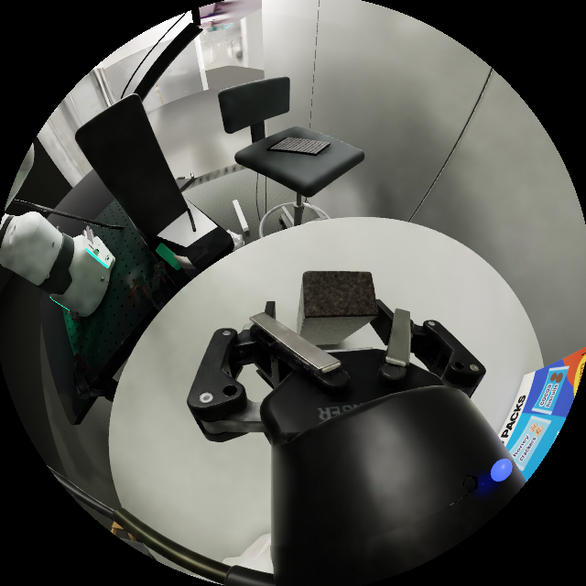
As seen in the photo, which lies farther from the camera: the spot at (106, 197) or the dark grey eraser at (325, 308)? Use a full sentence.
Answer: Of the spot at (106, 197) and the dark grey eraser at (325, 308), the one sitting further away is the spot at (106, 197).
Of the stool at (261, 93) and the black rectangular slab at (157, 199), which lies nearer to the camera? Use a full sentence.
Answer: Out of the stool at (261, 93) and the black rectangular slab at (157, 199), closest to the camera is the black rectangular slab.
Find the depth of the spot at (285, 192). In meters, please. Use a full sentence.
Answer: The spot at (285, 192) sits 1.813 meters from the camera.
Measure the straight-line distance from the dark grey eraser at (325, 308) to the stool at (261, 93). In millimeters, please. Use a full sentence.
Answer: Going straight from the dark grey eraser at (325, 308) to the stool at (261, 93) covers 1007 millimeters.
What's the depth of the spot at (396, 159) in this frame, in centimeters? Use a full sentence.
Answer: The z-distance from the camera to the spot at (396, 159) is 69.5 centimeters.
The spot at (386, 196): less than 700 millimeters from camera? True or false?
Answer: false
